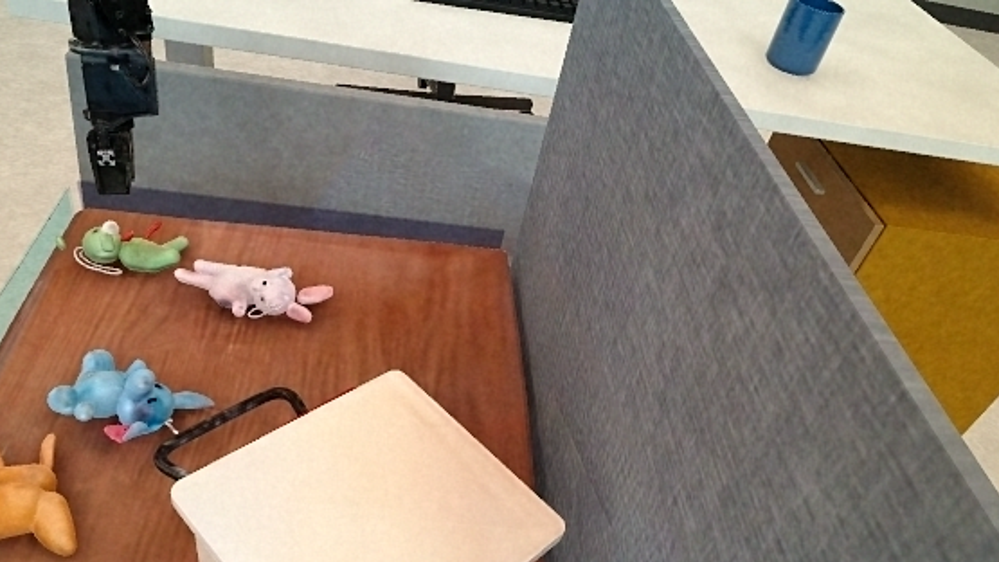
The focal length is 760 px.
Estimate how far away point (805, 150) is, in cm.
135.8
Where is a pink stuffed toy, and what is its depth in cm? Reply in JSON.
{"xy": [245, 287], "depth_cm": 61.6}
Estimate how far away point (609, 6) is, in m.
0.536
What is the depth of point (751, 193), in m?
0.312
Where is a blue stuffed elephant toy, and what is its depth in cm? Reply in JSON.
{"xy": [135, 398], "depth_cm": 50.3}
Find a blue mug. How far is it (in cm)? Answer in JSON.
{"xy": [787, 53], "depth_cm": 110.3}
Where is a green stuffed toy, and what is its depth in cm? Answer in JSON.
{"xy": [96, 247], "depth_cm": 61.7}
